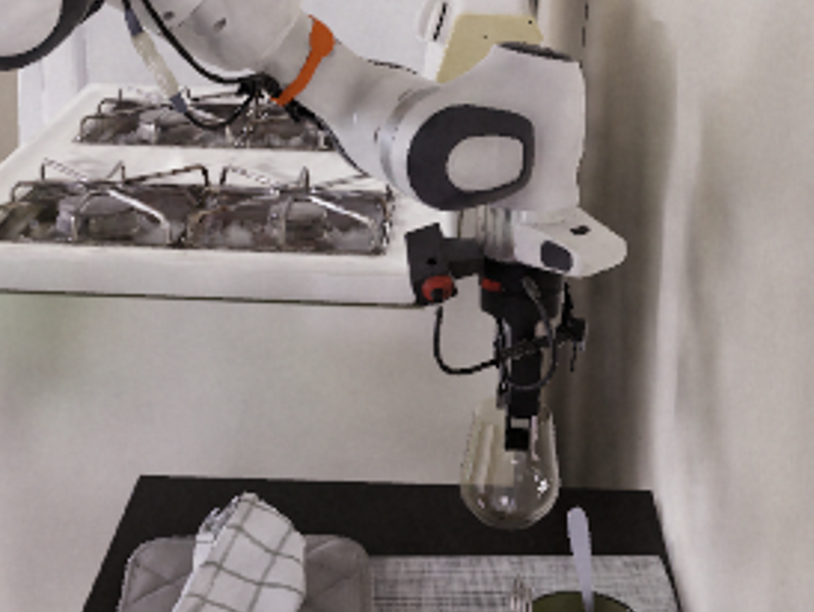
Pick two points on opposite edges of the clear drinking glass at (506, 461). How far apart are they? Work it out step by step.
Physical size ≈ 8.2 cm
Endpoints: (463, 461), (555, 461)
Size in pixels = 555 - 463 = 92 px
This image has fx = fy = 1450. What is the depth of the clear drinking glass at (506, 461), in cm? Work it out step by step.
Depth = focal length * physical size / size in pixels = 1450 * 8.2 / 92 = 129.2 cm
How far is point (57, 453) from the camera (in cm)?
156.4
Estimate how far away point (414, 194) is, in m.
1.150
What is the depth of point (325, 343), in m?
1.506
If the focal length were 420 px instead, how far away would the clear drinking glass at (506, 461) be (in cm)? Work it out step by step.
Depth = focal length * physical size / size in pixels = 420 * 8.2 / 92 = 37.4 cm
